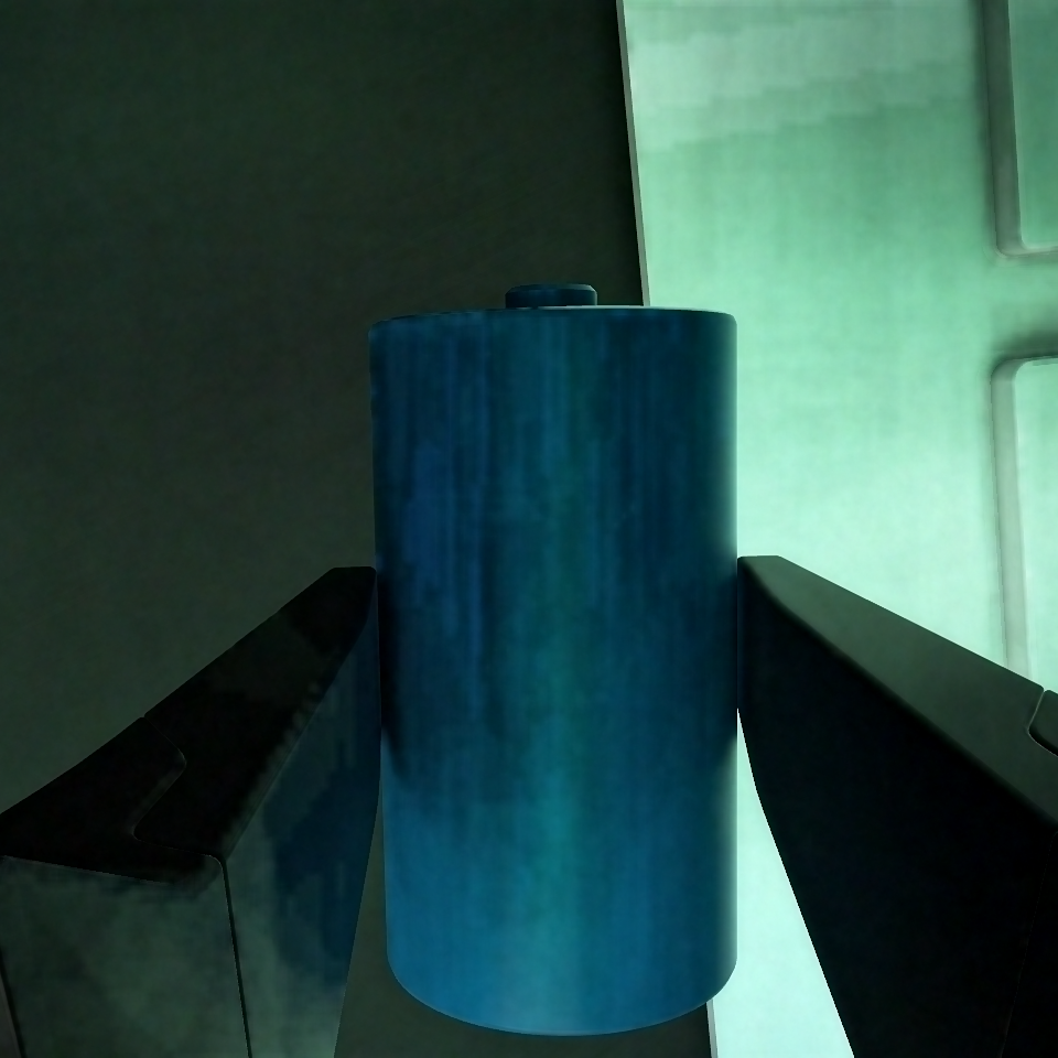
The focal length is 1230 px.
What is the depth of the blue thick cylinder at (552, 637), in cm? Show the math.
Real size ≈ 6.0 cm
Endpoints: (552, 284), (552, 1035)
Size in pixels = 1035 - 284 = 751 px
Depth = focal length * real size / size in pixels = 1230 * 6.0 / 751 = 9.8 cm
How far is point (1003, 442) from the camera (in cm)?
17.7
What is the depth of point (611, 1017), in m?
0.099
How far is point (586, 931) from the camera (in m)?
0.098
